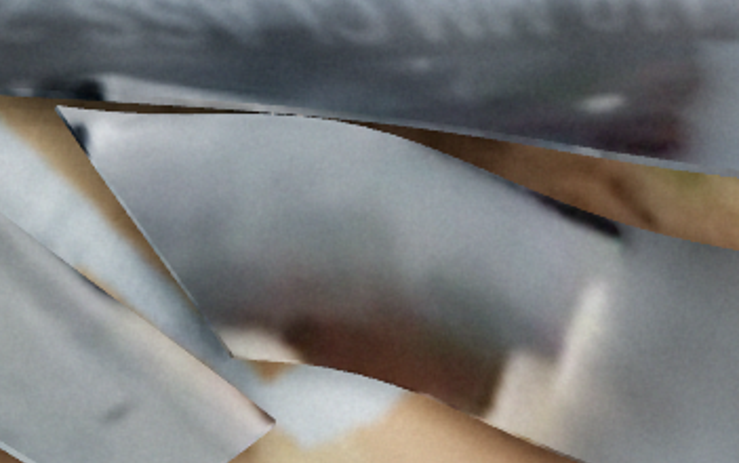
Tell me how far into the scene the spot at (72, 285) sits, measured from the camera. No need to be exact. About 39 centimeters
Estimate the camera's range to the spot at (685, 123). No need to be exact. About 40 centimeters
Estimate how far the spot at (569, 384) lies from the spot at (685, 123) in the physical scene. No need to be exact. About 5 centimeters
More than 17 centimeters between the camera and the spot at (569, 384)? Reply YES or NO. YES
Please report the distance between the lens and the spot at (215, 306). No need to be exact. About 39 centimeters
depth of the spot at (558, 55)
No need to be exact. About 42 centimeters
